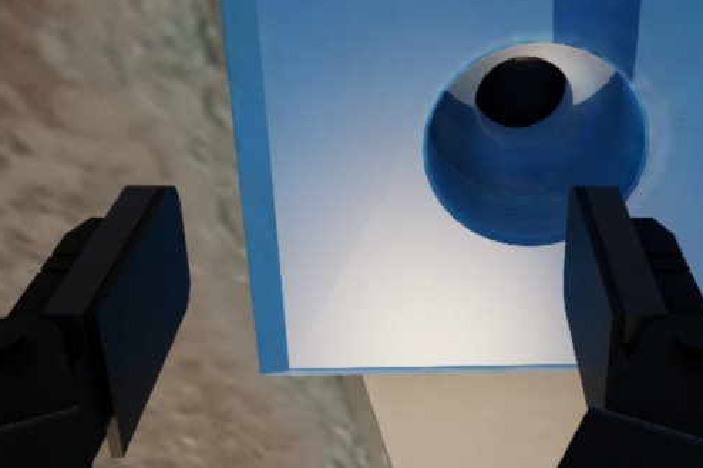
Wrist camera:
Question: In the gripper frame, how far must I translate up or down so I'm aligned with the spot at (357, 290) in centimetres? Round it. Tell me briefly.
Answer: Looks like 2 cm down.

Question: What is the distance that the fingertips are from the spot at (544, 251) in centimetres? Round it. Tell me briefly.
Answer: Estimated at 4 cm.

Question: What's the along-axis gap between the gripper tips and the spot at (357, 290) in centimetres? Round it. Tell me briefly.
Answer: 2 cm forward.

